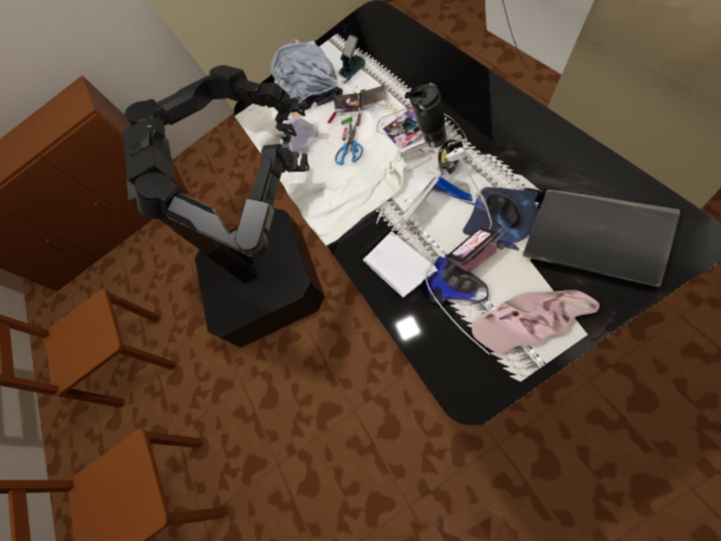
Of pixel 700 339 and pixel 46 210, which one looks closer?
pixel 700 339

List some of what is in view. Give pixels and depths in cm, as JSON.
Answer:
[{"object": "grey laptop", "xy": [625, 234], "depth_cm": 130.0}, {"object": "white spiral notepad", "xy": [383, 262], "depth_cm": 150.4}, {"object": "pink patterned cloth", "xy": [538, 317], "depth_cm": 128.0}, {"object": "chair", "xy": [135, 499], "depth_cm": 174.3}]

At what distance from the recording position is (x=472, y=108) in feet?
5.472

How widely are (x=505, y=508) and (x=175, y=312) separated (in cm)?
202.6

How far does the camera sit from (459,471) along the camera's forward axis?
1.875m

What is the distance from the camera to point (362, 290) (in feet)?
4.907

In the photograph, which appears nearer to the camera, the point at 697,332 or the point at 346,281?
the point at 697,332

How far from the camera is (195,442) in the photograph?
86.10 inches

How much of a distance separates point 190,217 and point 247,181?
160.6 cm

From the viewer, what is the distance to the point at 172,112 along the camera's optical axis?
1624mm

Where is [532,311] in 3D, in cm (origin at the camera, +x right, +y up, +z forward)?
(48.5, -11.4, 129.0)

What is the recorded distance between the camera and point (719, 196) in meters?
2.025

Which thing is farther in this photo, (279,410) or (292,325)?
(292,325)

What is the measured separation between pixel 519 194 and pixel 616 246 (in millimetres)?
322

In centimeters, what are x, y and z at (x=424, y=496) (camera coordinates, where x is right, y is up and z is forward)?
(26.0, -93.6, 187.3)

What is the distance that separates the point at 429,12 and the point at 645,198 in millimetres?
2358

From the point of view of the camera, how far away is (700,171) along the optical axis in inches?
72.53

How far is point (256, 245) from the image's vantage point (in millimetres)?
1368
